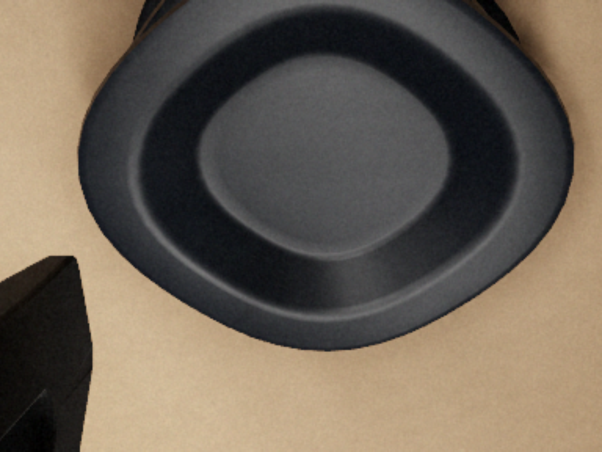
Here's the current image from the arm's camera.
Am I right that the spot at pixel (359, 411) is closer to the camera than the spot at pixel (504, 148), or not? No.
I'd like to know the distance between the spot at pixel (212, 451) and the black rounded disc @ (336, 149). Give it in millimetres. Digits only. 83
Find the distance between the black rounded disc @ (336, 149) and the camera. Give it in millimetres. Digits only. 134
farther from camera: the spot at pixel (19, 396) or the spot at pixel (88, 118)? spot at pixel (88, 118)
camera to the spot at pixel (447, 135) distance pls
Give it in millimetres. Digits only. 132
What's the distance from my viewpoint to the spot at pixel (138, 207) (millimetres)? Digits only. 133
